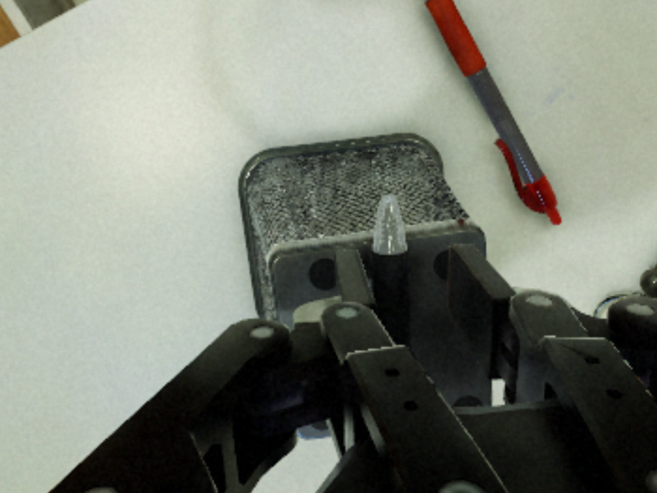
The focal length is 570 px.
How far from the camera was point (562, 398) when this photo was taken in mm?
94

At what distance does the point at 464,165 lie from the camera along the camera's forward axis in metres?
0.284

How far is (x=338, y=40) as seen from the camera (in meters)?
0.258

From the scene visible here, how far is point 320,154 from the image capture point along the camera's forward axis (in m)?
0.268

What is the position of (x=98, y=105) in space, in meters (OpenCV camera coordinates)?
(-0.107, -0.066, 0.256)

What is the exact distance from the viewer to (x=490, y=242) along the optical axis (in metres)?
0.298

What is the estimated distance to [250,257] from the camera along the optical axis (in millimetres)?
281

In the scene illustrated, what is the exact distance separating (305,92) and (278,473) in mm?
212

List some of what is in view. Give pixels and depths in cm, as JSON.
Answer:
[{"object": "red grey pen", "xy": [509, 130], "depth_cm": 26.9}]

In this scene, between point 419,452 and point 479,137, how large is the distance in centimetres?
22.6

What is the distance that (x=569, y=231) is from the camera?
11.83 inches

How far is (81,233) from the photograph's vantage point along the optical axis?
275mm

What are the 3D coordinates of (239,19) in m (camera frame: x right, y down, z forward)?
(-0.041, -0.103, 0.251)

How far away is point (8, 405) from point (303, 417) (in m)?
0.249

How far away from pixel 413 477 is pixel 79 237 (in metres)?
0.244
